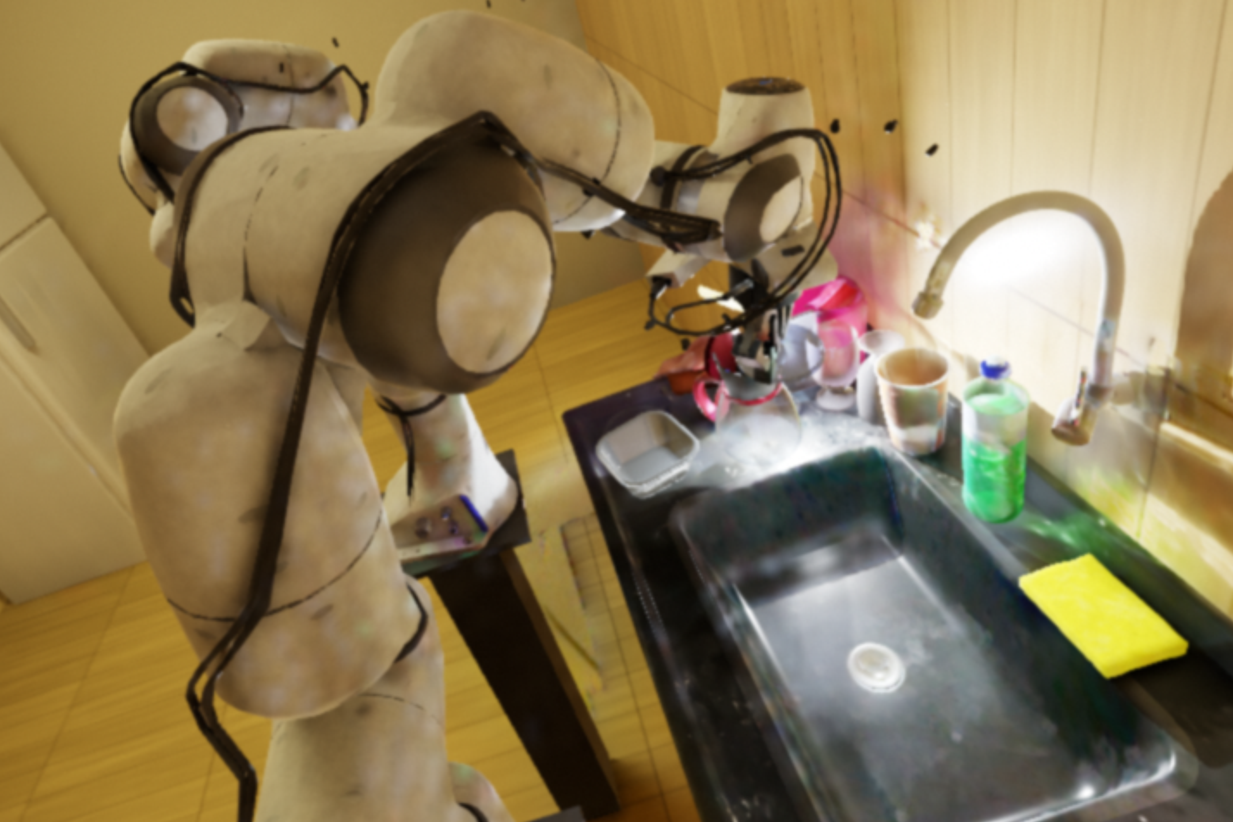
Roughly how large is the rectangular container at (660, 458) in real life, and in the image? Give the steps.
Physical size ≈ 12.0 cm
Edges: (622, 424), (677, 479)
Apparent size = √((677 - 622)² + (479 - 424)²) = 78 px
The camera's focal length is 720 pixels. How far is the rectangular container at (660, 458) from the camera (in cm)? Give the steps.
Distance = focal length · physical size / apparent size = 720 · 12.0 / 78 = 110.8 cm
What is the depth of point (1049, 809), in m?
0.682
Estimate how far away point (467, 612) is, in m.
1.137
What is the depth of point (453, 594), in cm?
111.5
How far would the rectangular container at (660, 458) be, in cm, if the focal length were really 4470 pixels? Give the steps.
Distance = focal length · physical size / apparent size = 4470 · 12.0 / 78 = 687.7 cm
